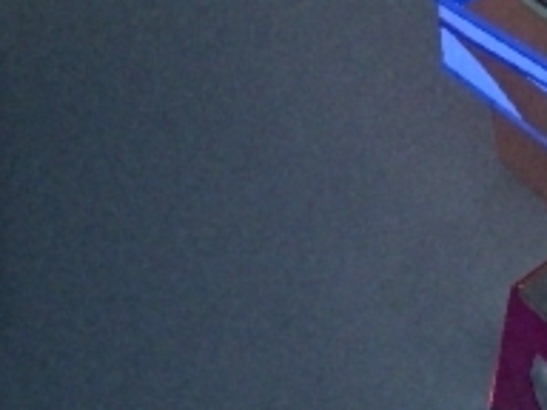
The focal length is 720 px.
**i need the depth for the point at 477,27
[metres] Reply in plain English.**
The range from the camera to the point at 477,27 is 1.39 metres.

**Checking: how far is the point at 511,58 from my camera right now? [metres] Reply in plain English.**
The depth of the point at 511,58 is 1.35 metres.

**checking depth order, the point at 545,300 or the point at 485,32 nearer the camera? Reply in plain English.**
Between the point at 545,300 and the point at 485,32, the one that comes first in depth is the point at 545,300.

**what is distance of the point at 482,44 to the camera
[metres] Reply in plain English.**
The range from the camera to the point at 482,44 is 1.43 metres.

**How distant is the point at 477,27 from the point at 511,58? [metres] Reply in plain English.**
Measured point to point, the point at 511,58 and the point at 477,27 are 0.10 metres apart.

